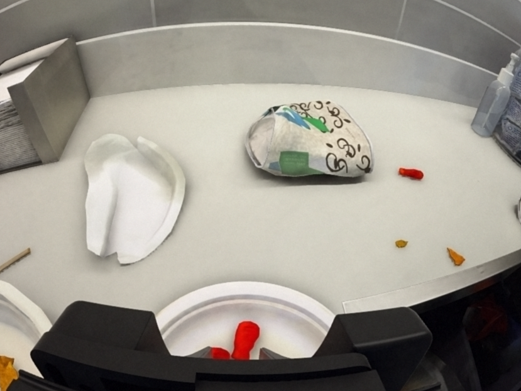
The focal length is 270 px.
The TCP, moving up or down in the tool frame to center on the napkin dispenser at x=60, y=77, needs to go 196 millimeters up.
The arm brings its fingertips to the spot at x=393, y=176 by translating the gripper 175 millimeters to the right, 70 millimeters up and 158 millimeters forward.
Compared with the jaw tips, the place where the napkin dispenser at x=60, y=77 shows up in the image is higher.
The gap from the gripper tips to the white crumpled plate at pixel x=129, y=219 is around 145 millimeters.
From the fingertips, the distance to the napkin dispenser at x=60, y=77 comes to 365 millimeters.
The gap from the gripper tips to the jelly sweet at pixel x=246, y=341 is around 15 millimeters.
